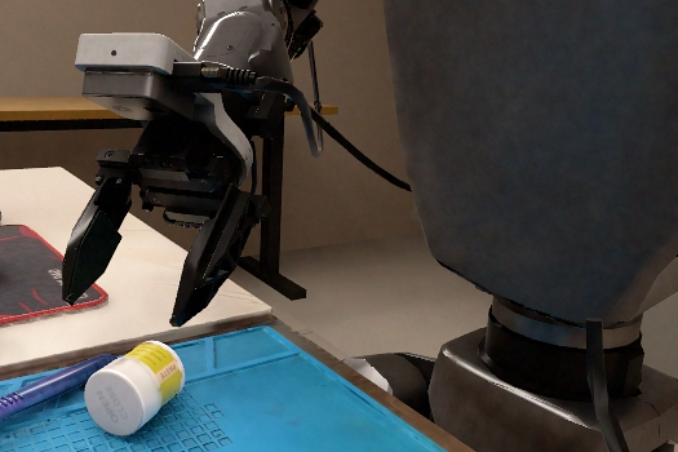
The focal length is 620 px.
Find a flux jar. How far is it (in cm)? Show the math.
Location: (154, 357)
Edge pixels: (142, 343), (178, 394)
Span in the image = √((178 - 142)² + (394 - 343)²) = 62 px
Physical span ≈ 3.3 cm
Depth = focal length × physical span / span in the image = 620 × 3.3 / 62 = 33.0 cm
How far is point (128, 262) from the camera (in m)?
0.541
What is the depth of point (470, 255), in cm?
36.0
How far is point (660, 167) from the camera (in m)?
0.255
